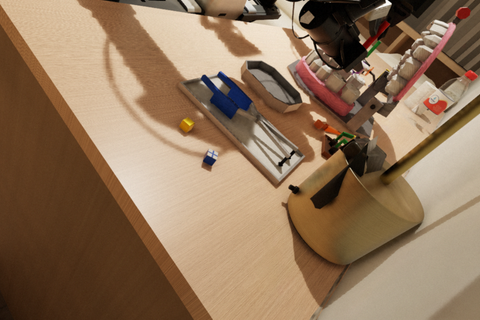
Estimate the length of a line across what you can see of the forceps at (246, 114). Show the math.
Real size ≈ 17.7 cm
Opposite edges: (203, 74), (291, 156)
Size in the image = √((291 - 203)² + (156 - 74)²) = 120 px
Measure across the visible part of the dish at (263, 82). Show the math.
Real size ≈ 13.6 cm
Opposite edges: (245, 60), (294, 110)
Size in the image = √((294 - 245)² + (110 - 60)²) = 70 px
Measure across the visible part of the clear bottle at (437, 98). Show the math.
Real size ≈ 6.3 cm
Opposite edges: (433, 92), (445, 109)
Size in the image = √((445 - 433)² + (109 - 92)²) = 21 px
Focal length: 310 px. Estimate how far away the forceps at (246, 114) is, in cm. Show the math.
Distance from the camera = focal length · real size / size in the image = 310 · 17.7 / 120 = 45.7 cm
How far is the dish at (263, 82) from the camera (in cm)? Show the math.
Distance from the camera = focal length · real size / size in the image = 310 · 13.6 / 70 = 60.2 cm
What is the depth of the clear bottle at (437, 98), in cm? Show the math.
Distance from the camera = focal length · real size / size in the image = 310 · 6.3 / 21 = 93.0 cm
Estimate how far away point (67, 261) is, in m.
0.454
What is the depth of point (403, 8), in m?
0.612
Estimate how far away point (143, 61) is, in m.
0.461
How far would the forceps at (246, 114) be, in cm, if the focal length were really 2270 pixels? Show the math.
Distance from the camera = focal length · real size / size in the image = 2270 · 17.7 / 120 = 334.8 cm
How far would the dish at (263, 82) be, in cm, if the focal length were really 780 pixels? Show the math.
Distance from the camera = focal length · real size / size in the image = 780 · 13.6 / 70 = 151.5 cm
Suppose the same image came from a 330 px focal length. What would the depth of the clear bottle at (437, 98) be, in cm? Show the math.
Distance from the camera = focal length · real size / size in the image = 330 · 6.3 / 21 = 99.0 cm
